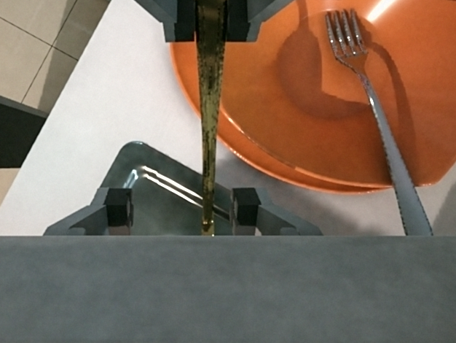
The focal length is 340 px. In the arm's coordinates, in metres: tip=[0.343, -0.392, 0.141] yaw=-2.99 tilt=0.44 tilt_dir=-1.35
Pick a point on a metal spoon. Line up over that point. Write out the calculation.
Metal spoon: at (211, 68)
Where the gripper would land: (185, 183)
Gap right in the image: about 0.014 m
Gap up in the image: about 0.062 m
Image right, in the arm's axes = (cos(yaw), sin(yaw)) = (cos(-2.99), sin(-2.99)) = (-0.989, -0.151)
Image up, in the arm's axes = (-sin(yaw), cos(yaw)) = (0.151, -0.989)
Move = gap right * image right + gap up * image up = 0.014 * (-0.989, -0.151) + 0.062 * (0.151, -0.989) = (-0.004, -0.063) m
Target = tip + move = (0.343, -0.392) + (-0.004, -0.063) = (0.339, -0.455) m
Length of the move = sqrt((-0.004)^2 + (-0.063)^2) = 0.063 m
Lined up to begin with (within 0.02 m)? 0.063 >= 0.02, so no
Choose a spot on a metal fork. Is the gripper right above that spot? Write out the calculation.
Metal fork: at (411, 216)
Where the gripper would land: (185, 183)
Gap right in the image: about 0.146 m
Gap up in the image: about -0.016 m
Image right, in the arm's axes = (cos(yaw), sin(yaw)) = (cos(-2.99), sin(-2.99)) = (-0.989, -0.151)
Image up, in the arm's axes = (-sin(yaw), cos(yaw)) = (0.151, -0.989)
Move = gap right * image right + gap up * image up = 0.146 * (-0.989, -0.151) + (-0.016) * (0.151, -0.989) = (-0.147, -0.006) m
Target = tip + move = (0.343, -0.392) + (-0.147, -0.006) = (0.196, -0.398) m
Length of the move = sqrt((-0.147)^2 + (-0.006)^2) = 0.147 m
Lined up (within 0.02 m)? 0.147 >= 0.02, so no
